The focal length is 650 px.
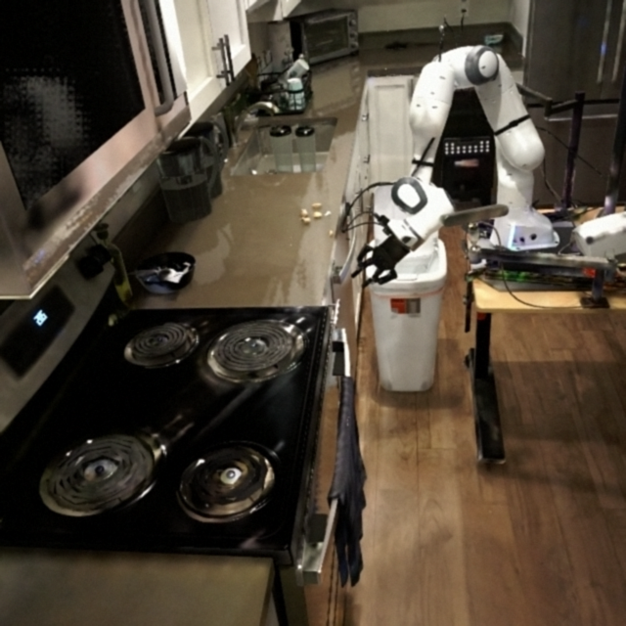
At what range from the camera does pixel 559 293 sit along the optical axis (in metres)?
2.005

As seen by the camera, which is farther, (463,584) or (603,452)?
(603,452)

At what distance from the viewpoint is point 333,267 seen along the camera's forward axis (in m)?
2.060

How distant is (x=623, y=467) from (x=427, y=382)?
0.799 meters

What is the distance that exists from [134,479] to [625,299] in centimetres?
150.2

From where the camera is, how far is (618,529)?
6.949 feet

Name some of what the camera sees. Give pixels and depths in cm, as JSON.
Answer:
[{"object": "white trash bin", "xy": [416, 344], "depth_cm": 263.6}, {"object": "dark water filter pitcher", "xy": [186, 171], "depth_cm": 214.3}, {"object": "dark towel", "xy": [344, 486], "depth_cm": 126.2}, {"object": "translucent green cylinder", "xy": [281, 141], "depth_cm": 292.9}]

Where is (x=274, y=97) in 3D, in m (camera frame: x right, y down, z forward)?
(-0.190, -1.059, 3.195)

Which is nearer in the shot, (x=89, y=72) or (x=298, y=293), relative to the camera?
(x=89, y=72)

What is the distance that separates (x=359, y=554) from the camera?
1459mm

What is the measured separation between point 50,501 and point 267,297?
77.1cm

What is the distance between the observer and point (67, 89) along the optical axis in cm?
93.8

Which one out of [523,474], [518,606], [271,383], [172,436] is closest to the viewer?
[172,436]

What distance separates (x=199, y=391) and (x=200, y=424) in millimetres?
109

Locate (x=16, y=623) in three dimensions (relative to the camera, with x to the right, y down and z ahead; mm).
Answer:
(-459, 481, 1006)

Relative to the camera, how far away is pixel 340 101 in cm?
338.1

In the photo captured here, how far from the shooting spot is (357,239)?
3078 millimetres

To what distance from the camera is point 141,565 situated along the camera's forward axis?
3.528 ft
